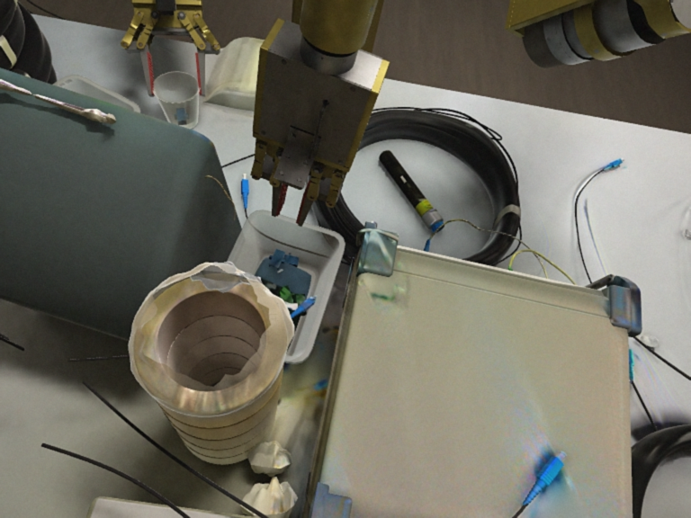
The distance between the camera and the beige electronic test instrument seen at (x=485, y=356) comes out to 424mm.
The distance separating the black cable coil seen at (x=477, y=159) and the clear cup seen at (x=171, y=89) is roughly 479mm.
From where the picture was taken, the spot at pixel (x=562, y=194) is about 787mm away.
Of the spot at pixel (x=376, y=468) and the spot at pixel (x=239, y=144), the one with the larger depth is the spot at pixel (x=239, y=144).
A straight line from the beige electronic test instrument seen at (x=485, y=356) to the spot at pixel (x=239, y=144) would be 496mm long.
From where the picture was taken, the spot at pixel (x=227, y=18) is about 2010mm away.
